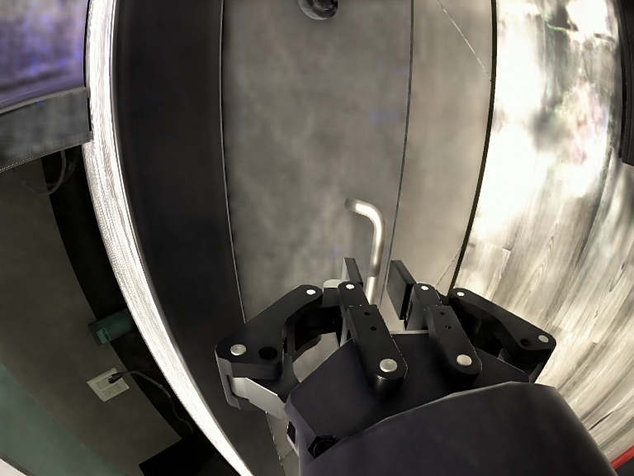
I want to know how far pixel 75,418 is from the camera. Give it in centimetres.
50.4 centimetres

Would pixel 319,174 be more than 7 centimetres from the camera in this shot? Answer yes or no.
yes

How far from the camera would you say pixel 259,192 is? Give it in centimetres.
11.6 centimetres

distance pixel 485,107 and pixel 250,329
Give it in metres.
0.702 metres

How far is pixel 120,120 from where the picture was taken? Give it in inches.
2.2 inches

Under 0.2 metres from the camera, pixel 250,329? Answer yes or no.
yes

